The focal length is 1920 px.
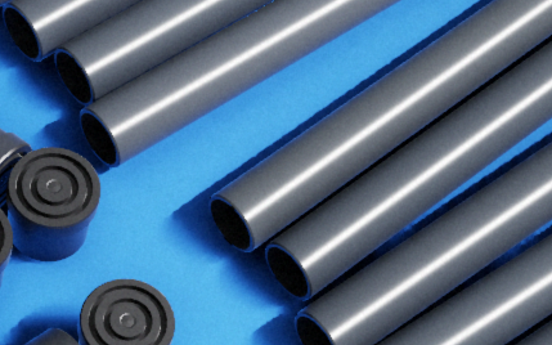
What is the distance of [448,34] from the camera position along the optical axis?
75.3 cm

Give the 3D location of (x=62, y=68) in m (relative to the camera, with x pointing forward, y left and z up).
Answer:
(0.730, 0.081, 0.039)

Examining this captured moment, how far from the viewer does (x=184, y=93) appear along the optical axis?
713 millimetres

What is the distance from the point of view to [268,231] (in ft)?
2.293

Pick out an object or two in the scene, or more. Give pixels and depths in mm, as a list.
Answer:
- tube (436,85): 736 mm

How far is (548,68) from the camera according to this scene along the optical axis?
0.747 meters

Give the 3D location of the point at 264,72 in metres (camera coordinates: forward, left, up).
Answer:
(0.733, 0.004, 0.038)

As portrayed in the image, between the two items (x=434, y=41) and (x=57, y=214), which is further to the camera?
(x=434, y=41)

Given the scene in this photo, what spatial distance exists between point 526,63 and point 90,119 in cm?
17.3

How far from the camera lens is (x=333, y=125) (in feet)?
2.355

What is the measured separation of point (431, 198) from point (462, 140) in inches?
1.02

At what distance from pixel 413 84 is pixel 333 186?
0.173 feet

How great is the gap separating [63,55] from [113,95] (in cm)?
3.2

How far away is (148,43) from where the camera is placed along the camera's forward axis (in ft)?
2.370

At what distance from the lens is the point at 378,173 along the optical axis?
71.3 centimetres

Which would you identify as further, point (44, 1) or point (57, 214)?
point (44, 1)

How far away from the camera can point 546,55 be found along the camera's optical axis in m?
0.752
